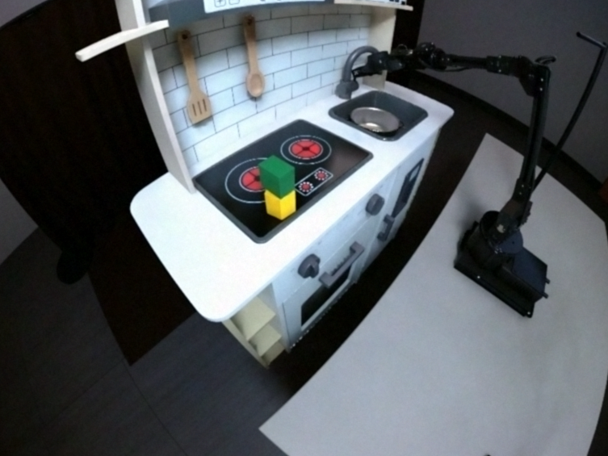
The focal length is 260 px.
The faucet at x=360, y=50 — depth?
0.520 m.
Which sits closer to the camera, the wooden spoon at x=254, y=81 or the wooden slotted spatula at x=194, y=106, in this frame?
The wooden slotted spatula.
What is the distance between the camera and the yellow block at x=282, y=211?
0.344 m.
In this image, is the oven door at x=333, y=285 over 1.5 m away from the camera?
No.
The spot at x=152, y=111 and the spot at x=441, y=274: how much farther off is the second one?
0.133 m.
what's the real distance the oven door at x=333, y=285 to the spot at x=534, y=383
0.543 m.
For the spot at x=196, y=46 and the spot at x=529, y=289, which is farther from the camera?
The spot at x=529, y=289.
